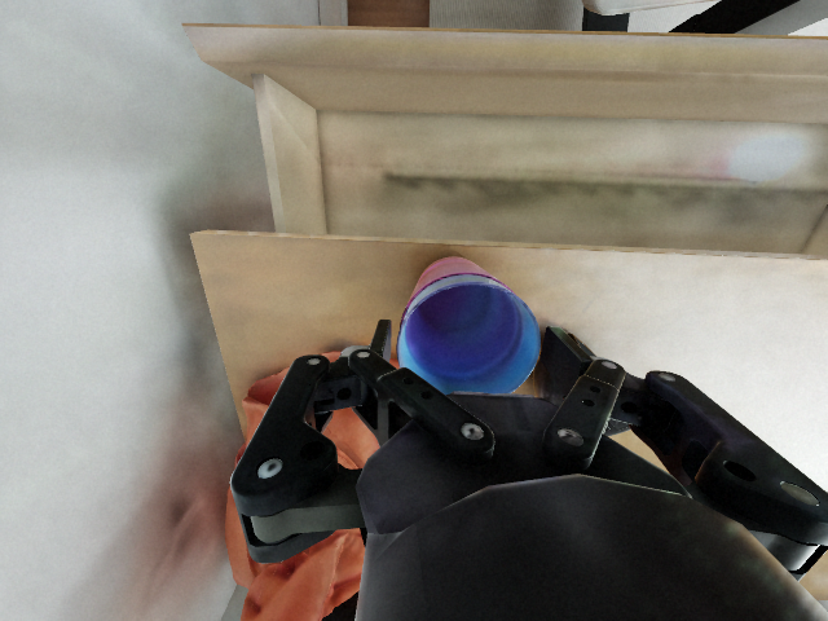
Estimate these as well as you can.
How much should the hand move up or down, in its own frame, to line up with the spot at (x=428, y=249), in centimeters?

3.5 up

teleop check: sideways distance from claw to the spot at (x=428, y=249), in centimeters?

2.0 to the left

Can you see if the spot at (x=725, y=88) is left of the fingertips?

No

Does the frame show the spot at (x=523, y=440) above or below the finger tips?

Below

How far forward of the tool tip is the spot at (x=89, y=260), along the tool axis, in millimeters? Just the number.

41

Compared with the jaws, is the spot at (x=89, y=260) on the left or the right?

left

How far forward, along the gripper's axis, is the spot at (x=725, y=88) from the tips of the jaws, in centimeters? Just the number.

16.8

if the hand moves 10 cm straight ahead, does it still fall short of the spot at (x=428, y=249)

No

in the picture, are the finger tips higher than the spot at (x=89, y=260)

No

